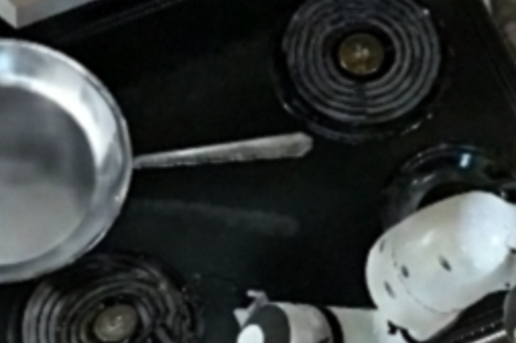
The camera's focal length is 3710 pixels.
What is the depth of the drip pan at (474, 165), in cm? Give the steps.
Real span ~ 15.8 cm
Edges: (379, 199), (498, 150)
Apparent span = sqrt((498 - 379)**2 + (199 - 150)**2) = 129 px
Distance from the camera = focal length * real span / apparent span = 3710 * 15.8 / 129 = 454.4 cm
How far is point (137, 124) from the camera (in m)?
4.426
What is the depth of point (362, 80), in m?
4.499
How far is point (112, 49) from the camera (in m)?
4.465
